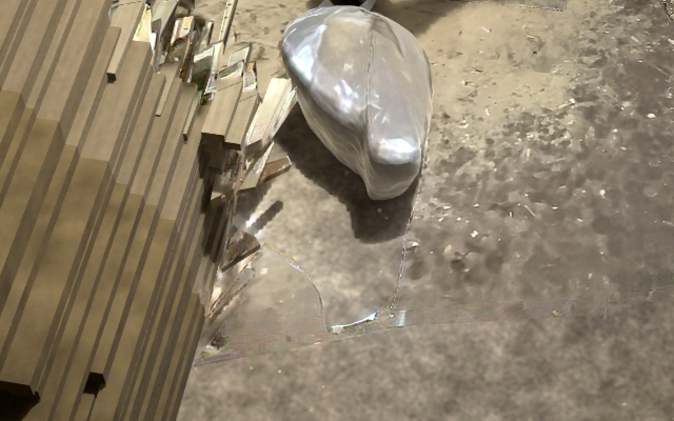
depth difference (the translucent plastic bag located at column 341, row 92 farther than the surface at column 24, row 302): 0.43 metres.
the surface at column 6, row 302 distance from lens: 1.89 metres.
the surface at column 399, row 165 depth (from camera): 2.29 metres.
the surface at column 34, row 9 observed depth: 2.02 metres.
